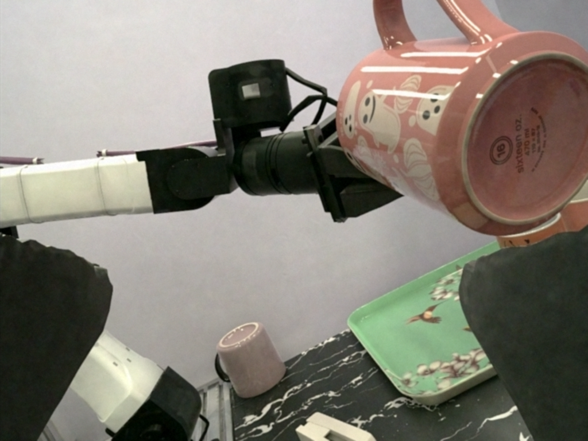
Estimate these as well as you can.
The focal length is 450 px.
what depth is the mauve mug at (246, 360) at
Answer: ~0.678 meters
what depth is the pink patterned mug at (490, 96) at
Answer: ~0.174 meters
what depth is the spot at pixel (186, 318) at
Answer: ~0.788 meters
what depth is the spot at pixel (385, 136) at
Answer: ~0.218 meters
